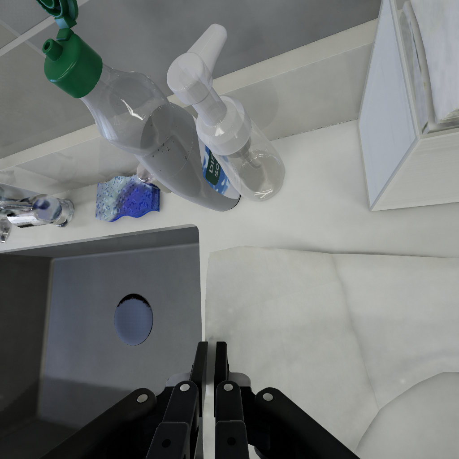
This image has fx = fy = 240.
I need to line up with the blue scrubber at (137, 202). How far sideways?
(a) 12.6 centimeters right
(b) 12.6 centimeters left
(b)
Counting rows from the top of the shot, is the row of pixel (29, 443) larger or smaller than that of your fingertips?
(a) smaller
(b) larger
(b)
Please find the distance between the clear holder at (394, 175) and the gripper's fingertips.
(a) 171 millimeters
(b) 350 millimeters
(a)
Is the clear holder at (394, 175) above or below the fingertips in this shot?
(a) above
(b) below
(a)
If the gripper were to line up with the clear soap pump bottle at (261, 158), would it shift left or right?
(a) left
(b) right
(b)
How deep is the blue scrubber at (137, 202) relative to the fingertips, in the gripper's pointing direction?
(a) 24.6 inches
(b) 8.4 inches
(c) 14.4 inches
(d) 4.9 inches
(b)
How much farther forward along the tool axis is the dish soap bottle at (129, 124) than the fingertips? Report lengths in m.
0.015 meters
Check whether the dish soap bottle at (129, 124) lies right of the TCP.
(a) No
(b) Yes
(a)
